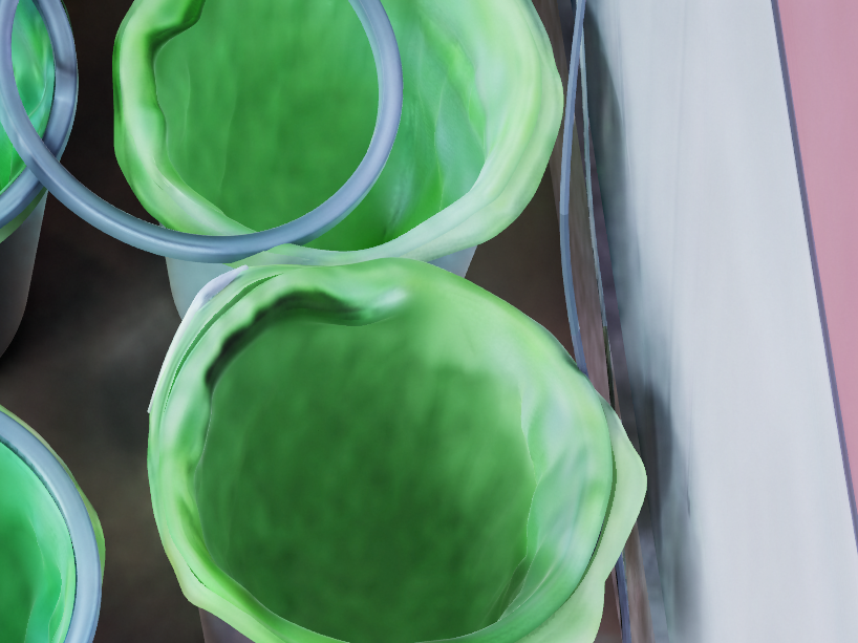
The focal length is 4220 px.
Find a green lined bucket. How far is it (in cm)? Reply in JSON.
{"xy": [340, 508], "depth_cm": 275.9}
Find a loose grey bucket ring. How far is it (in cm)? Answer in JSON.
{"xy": [228, 248], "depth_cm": 256.8}
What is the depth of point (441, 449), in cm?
270.1
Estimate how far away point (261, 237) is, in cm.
257.8
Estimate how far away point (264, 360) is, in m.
2.566
